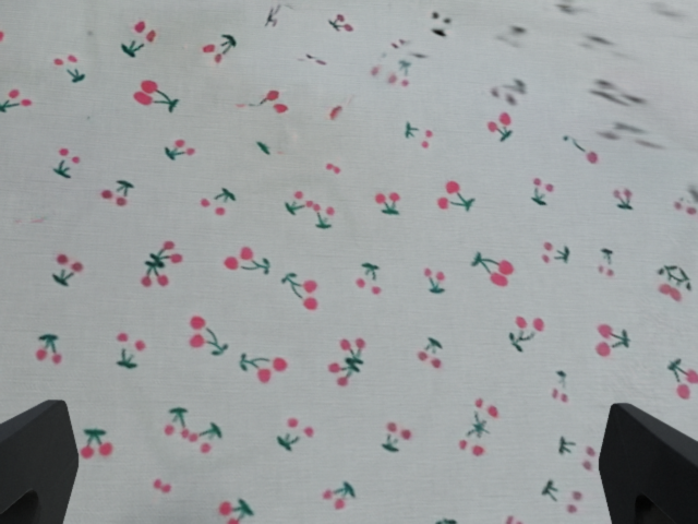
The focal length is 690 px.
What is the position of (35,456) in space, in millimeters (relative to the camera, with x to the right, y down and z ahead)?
(-46, 29, 103)

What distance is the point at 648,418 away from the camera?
4.11 inches

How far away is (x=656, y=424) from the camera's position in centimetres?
10.2

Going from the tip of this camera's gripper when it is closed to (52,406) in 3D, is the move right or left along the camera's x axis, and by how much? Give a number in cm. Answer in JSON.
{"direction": "left", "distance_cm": 4.5}

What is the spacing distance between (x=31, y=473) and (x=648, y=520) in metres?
0.09

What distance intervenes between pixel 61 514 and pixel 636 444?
9.1 centimetres

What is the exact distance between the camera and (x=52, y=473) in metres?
0.11

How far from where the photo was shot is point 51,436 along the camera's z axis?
108mm

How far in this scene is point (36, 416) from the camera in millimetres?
104

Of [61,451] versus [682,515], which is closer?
[682,515]

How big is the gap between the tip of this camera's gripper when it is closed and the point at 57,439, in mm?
45

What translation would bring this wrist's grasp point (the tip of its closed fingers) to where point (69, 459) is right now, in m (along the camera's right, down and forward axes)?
(-0.045, 0.004, -0.002)

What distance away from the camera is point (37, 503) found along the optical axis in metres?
0.10

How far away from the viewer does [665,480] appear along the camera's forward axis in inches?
3.71

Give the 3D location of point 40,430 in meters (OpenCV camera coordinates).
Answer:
(-0.046, 0.025, 0.105)

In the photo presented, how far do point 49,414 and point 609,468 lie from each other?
90mm

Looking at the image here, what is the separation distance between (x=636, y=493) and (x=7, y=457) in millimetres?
90

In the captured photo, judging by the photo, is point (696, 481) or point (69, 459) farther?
point (69, 459)

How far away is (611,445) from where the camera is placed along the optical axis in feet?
0.37

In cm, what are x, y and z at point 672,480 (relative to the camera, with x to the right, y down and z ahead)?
(4.3, 2.9, 9.2)

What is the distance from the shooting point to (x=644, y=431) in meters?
0.10

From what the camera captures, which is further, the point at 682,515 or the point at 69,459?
the point at 69,459
